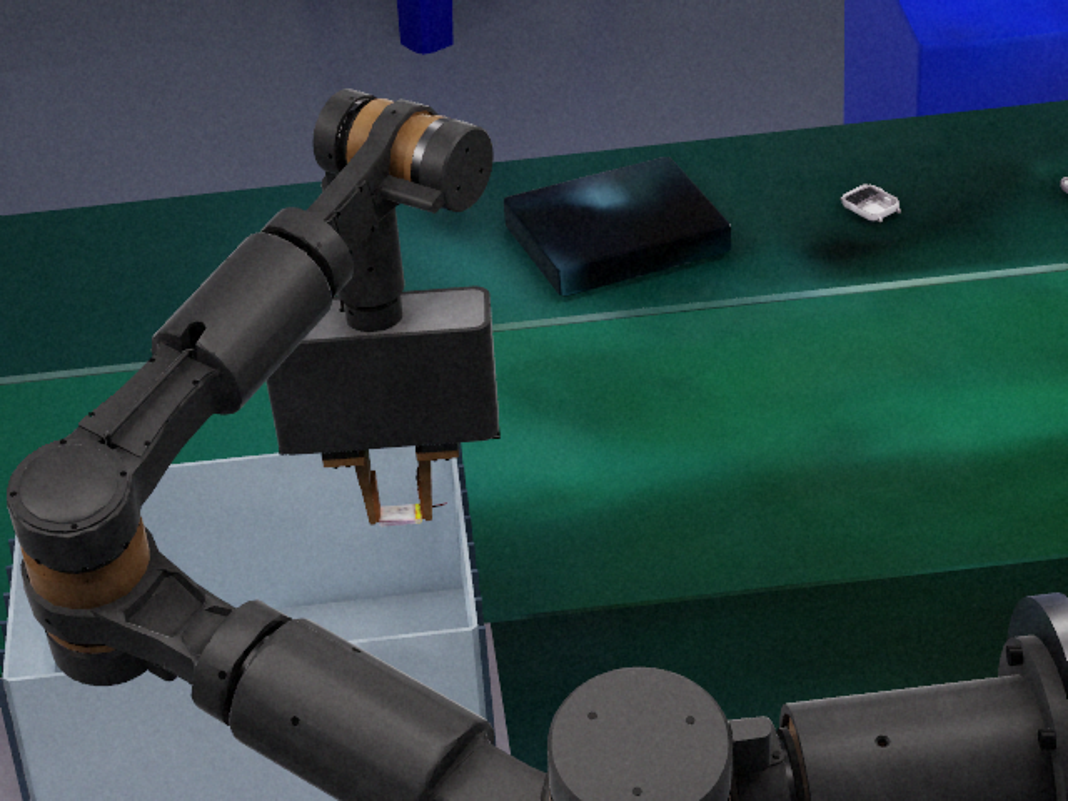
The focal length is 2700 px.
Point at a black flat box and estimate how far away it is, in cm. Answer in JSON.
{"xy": [598, 247], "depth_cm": 226.4}
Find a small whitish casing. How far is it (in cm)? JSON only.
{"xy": [875, 209], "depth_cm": 233.6}
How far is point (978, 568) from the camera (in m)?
1.943
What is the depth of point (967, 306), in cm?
221.6
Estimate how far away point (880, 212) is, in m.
2.319
